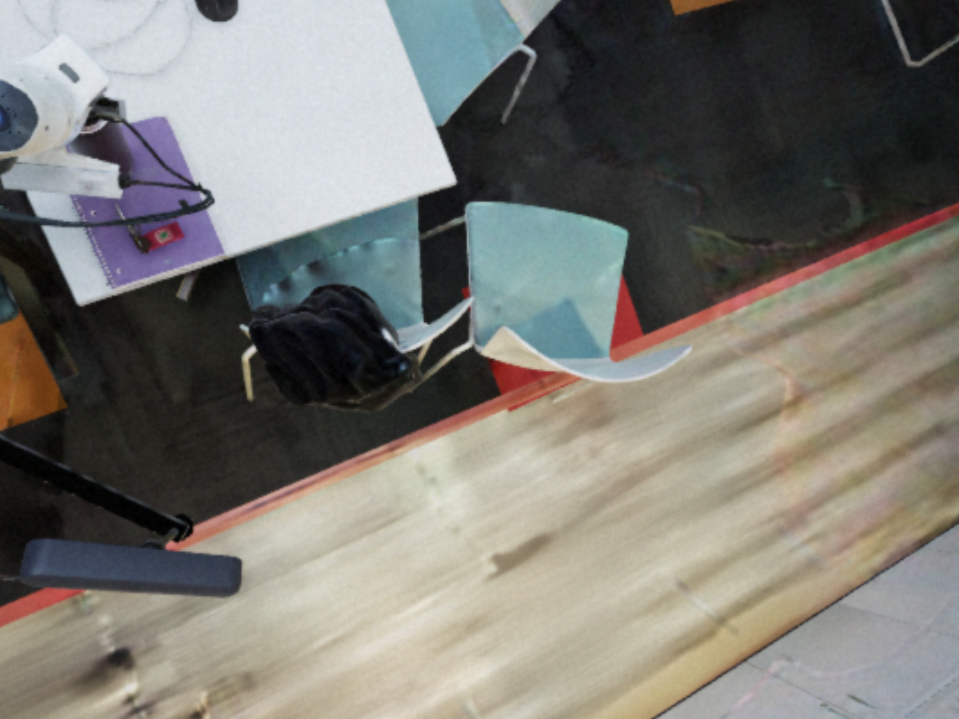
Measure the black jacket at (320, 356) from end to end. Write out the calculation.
True size ≈ 24.6 cm
Endpoints: (271, 381), (389, 323)
Size in the image = √((389 - 271)² + (381 - 323)²) = 131 px
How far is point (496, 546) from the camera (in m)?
2.068
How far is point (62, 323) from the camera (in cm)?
170.8
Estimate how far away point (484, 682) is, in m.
2.046
